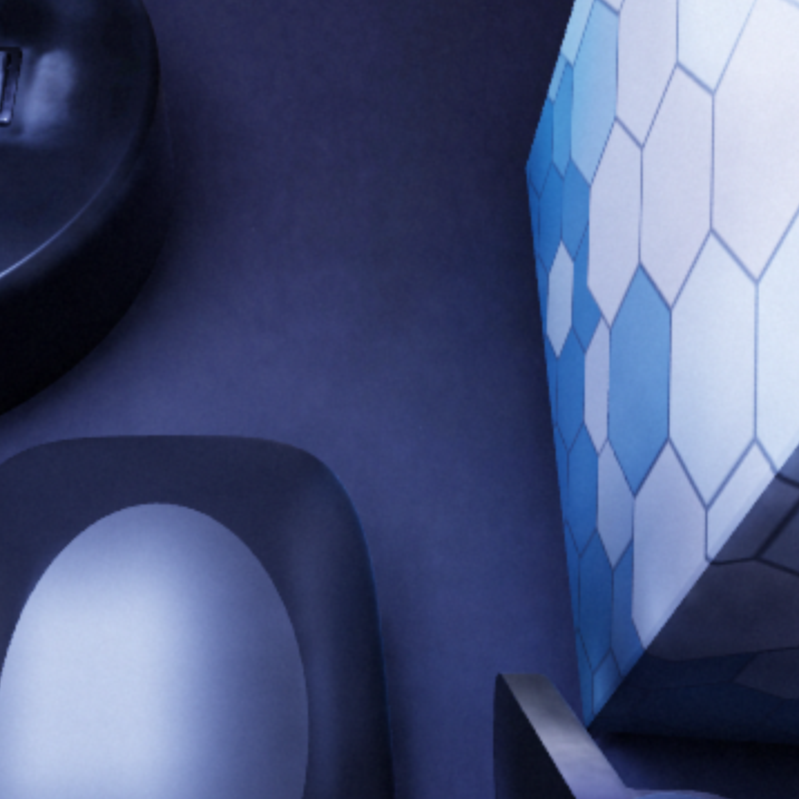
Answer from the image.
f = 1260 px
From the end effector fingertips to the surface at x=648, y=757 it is 6.5 centimeters.
